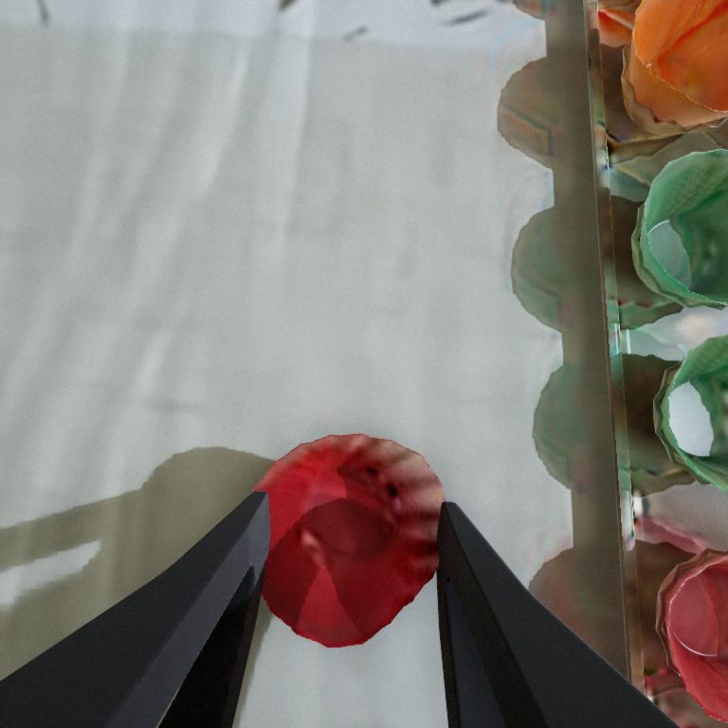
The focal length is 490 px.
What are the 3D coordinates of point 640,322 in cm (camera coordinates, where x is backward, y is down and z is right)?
(-14.5, -1.2, 8.3)

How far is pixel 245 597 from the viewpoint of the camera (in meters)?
0.093

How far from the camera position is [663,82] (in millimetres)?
129

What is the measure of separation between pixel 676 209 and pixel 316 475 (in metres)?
0.130

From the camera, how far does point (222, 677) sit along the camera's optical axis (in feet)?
0.279

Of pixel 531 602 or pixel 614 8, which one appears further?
pixel 614 8

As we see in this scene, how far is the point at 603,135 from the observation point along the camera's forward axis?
147mm

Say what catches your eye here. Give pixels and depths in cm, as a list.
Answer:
- red baking cup [387,490]: 12.6 cm

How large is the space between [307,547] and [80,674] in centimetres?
7.2

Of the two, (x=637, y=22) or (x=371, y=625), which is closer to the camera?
(x=371, y=625)

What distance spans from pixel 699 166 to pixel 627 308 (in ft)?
0.135

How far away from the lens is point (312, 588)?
113 millimetres

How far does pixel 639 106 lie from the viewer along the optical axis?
14.0cm

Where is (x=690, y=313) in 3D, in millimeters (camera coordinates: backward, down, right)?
(-146, -15, 98)

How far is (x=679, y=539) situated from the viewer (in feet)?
0.452

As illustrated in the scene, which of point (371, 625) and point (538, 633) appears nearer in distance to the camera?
point (538, 633)

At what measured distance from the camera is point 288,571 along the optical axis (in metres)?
0.112
